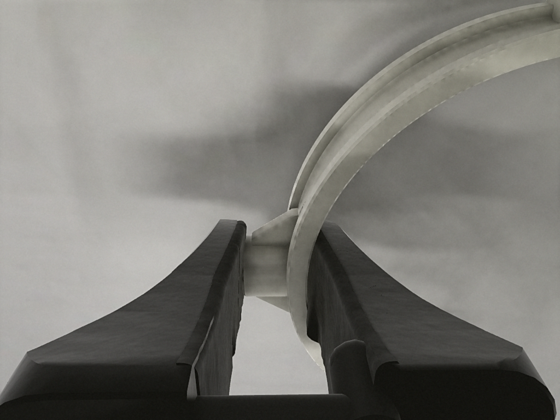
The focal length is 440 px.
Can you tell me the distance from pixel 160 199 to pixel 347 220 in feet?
0.21

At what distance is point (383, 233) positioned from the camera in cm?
15.5

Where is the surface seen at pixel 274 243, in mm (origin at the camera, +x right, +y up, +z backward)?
(-1, -8, -111)

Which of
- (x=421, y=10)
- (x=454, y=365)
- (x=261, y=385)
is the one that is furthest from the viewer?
(x=261, y=385)

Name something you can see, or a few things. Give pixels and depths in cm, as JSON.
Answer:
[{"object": "white pipe clamp", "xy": [454, 65], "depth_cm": 8.0}]

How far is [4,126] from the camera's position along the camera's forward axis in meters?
0.13

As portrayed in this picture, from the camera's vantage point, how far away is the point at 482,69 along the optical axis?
0.08 meters

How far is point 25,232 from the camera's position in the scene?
6.03 inches

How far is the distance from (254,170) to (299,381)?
0.11m

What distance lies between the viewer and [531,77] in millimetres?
125

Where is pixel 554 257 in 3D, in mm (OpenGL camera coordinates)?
(100, -17, -162)

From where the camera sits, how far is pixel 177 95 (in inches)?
5.00

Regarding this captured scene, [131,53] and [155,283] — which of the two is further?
[155,283]

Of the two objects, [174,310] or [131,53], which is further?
[131,53]

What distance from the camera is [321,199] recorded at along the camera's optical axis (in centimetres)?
9.4

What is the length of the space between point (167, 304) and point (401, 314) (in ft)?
0.12

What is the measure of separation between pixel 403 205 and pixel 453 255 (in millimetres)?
31

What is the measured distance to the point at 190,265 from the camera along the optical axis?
0.09 m
